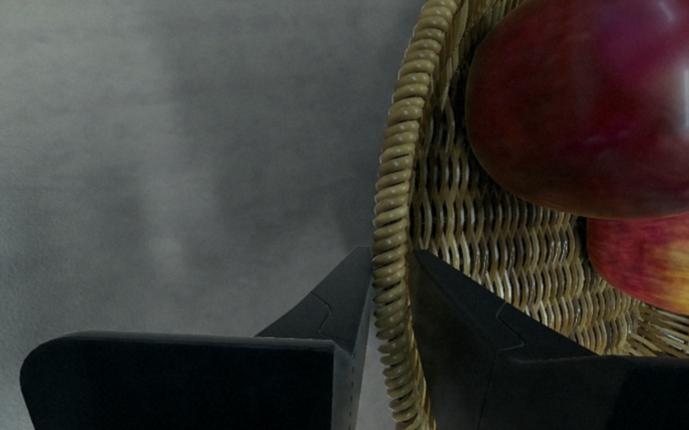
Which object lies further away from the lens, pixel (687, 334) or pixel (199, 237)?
pixel (687, 334)
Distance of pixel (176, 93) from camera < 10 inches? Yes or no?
yes
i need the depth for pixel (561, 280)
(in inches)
7.2 inches
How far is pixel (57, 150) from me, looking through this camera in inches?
4.4 inches
